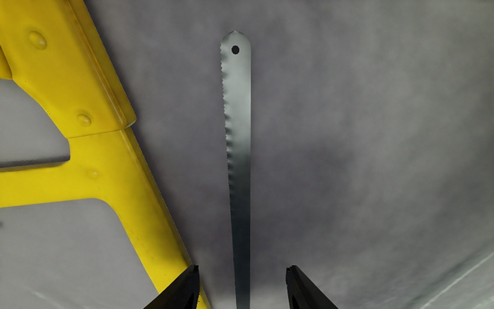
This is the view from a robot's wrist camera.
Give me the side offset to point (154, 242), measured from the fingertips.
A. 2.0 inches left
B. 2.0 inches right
A
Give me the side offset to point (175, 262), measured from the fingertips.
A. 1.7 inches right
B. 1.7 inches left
B
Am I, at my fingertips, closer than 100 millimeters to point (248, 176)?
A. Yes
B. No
A
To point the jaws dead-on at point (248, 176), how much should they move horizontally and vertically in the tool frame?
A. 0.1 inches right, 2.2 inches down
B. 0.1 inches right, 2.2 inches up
B
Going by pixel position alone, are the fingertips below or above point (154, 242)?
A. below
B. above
A
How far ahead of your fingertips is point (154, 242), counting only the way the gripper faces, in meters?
0.006 meters
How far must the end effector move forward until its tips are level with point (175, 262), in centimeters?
1.1 centimeters
